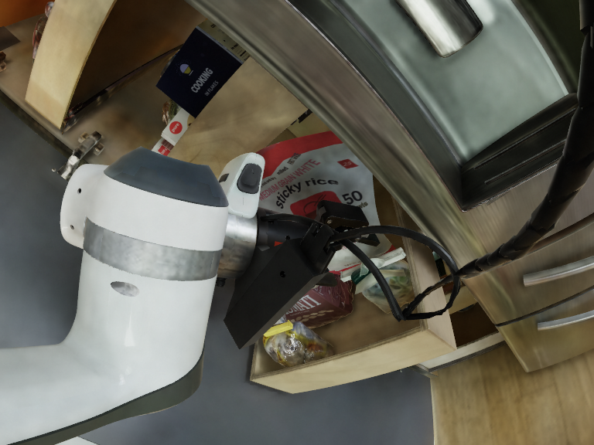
depth of pixel [7, 147] = 33.0 centimeters
pixel [240, 78]/pixel [203, 143] farther from lens = pixel [203, 143]
3D distance between pixel [158, 279] and pixel [222, 45] = 32.6 centimeters
